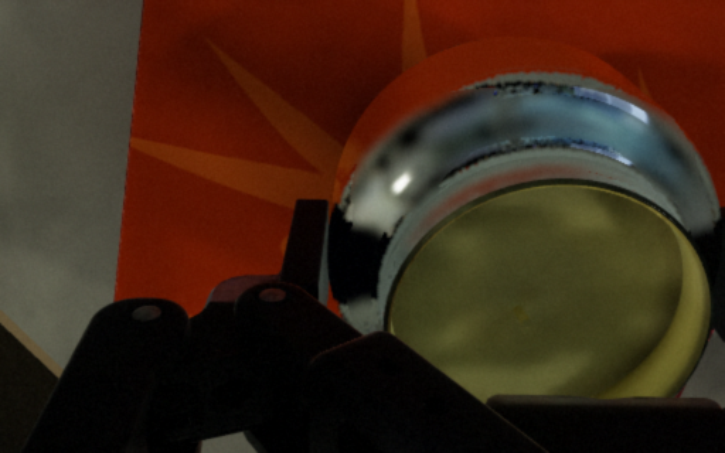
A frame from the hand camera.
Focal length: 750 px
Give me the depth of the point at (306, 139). From the viewpoint of this photo, the point at (306, 139) is 0.224 metres away.
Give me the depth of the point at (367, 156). From the viewpoint of this photo, the point at (367, 156) is 0.146 metres away.
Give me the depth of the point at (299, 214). From the viewpoint of this photo, the point at (299, 214) is 0.152 metres away.
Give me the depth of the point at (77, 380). From the viewpoint of this photo, the point at (77, 380) is 0.097 metres away.
